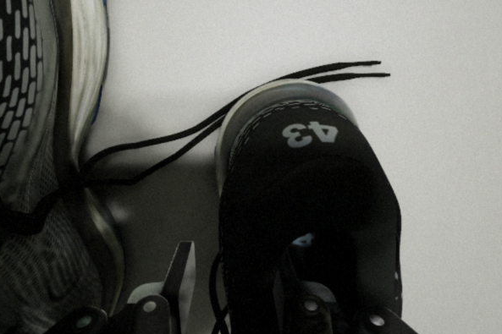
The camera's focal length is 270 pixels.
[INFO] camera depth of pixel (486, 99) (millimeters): 160
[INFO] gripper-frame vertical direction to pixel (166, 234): down
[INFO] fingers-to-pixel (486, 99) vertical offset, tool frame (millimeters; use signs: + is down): -75
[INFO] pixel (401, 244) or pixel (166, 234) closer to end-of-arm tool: pixel (166, 234)
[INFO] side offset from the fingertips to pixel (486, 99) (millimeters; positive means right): +151
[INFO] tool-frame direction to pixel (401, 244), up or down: down
